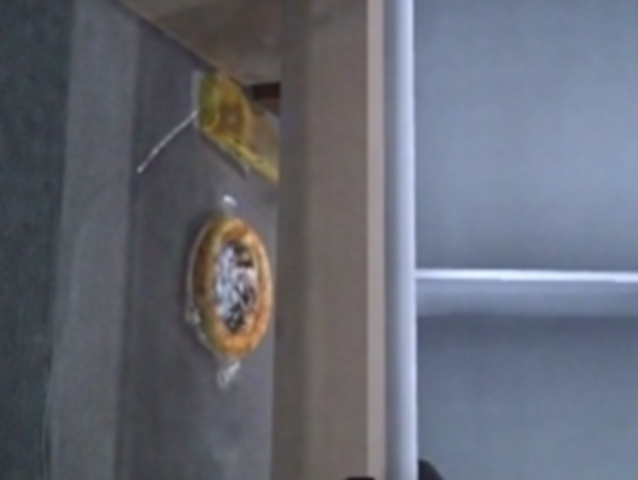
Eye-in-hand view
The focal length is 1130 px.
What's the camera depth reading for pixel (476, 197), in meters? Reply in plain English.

Estimated at 0.18 metres.

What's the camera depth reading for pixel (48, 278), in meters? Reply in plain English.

Estimated at 1.62 metres.

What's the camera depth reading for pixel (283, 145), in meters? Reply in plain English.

Estimated at 1.66 metres.

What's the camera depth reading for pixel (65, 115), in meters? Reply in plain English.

Estimated at 1.68 metres.

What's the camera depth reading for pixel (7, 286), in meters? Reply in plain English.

Estimated at 1.53 metres.

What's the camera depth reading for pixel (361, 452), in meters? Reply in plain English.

Estimated at 1.54 metres.

